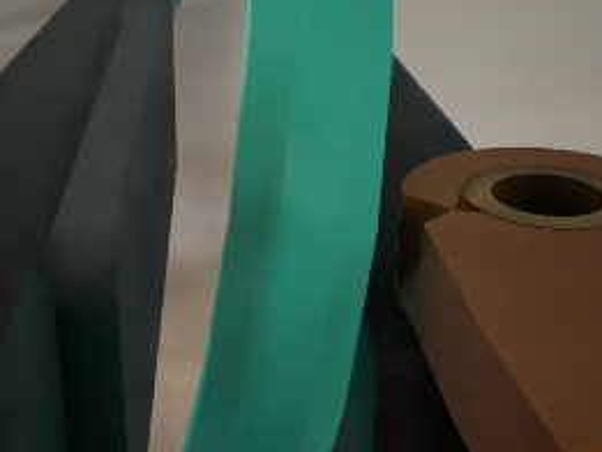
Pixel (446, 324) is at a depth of 3.3 centimeters.
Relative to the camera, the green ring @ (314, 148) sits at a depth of 3.5 centimeters.
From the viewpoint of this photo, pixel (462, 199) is 3.9 centimeters away.
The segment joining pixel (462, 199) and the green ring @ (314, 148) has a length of 0.7 centimeters.
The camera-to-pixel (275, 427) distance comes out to 3.6 centimeters.
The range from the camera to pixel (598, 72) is 13.4 centimeters.
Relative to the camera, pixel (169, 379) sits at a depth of 14.9 centimeters.
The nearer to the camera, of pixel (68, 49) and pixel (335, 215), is pixel (335, 215).
